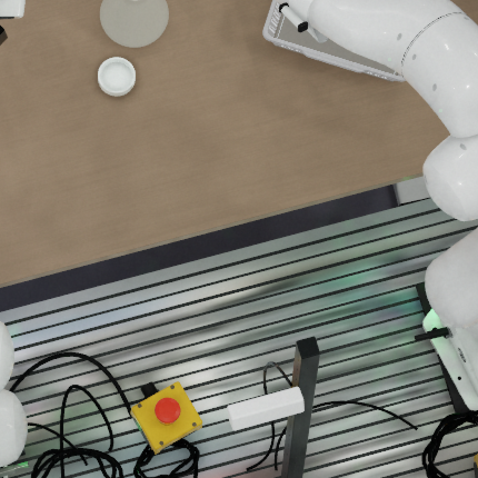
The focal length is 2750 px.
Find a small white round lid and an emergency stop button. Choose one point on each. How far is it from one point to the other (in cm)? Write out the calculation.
Small white round lid: at (119, 80), depth ≈ 397.6 cm
Emergency stop button: at (159, 419), depth ≈ 387.5 cm
Difference across the image ≈ 48.4 cm
Depth difference = 397.6 - 387.5 = 10.1 cm
Straight-line distance = √(difference across the image² + depth difference²) = √(48.4² + 10.1²) = 49.4 cm
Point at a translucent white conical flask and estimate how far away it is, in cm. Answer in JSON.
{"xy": [126, 3], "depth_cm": 388.3}
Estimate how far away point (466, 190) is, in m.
3.336
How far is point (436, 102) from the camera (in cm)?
334.7
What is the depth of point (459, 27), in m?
3.348
